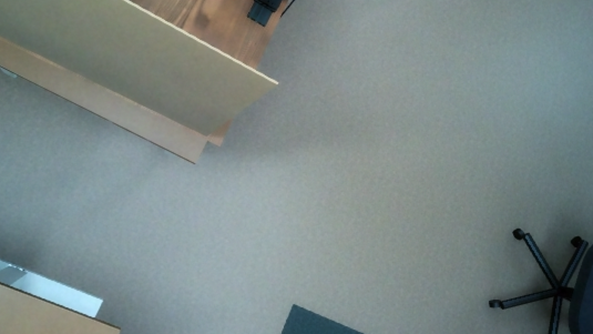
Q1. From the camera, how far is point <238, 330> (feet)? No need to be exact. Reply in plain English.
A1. Estimated at 7 ft.

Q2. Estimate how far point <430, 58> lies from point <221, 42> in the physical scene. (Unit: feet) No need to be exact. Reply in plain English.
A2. About 5 ft.

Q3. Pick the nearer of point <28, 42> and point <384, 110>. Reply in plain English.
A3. Going with point <28, 42>.

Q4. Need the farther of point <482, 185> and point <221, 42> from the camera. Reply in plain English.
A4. Point <482, 185> is deeper.

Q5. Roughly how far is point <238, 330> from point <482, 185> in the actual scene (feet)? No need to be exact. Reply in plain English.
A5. Just about 5 ft.

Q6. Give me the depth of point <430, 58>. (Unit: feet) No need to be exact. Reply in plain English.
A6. Around 9 ft.

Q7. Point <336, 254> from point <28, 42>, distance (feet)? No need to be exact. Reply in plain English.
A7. My estimate is 5 ft.

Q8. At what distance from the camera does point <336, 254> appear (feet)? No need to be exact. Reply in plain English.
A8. Point <336, 254> sits about 8 ft away.

